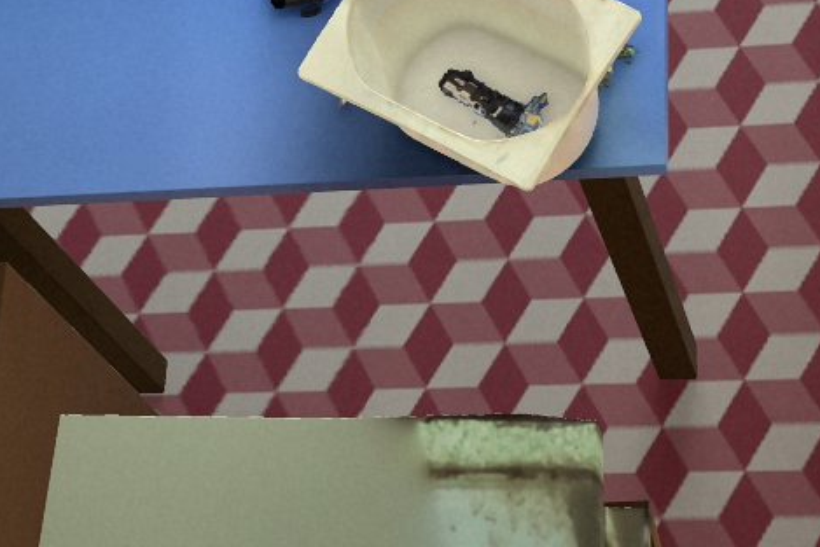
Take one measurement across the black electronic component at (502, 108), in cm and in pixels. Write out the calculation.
True size ≈ 8.5 cm
Endpoints: (440, 90), (543, 120)
Size in pixels = √((543 − 440)² + (120 − 90)²) = 107 px
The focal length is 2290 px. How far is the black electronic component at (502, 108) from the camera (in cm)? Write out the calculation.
Depth = focal length × true size ÷ size in pixels = 2290 × 8.5 ÷ 107 = 181.9 cm
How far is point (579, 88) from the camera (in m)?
1.701
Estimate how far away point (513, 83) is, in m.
1.718
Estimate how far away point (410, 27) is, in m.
1.731
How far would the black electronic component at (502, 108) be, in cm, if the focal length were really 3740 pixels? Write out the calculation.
Depth = focal length × true size ÷ size in pixels = 3740 × 8.5 ÷ 107 = 297.1 cm
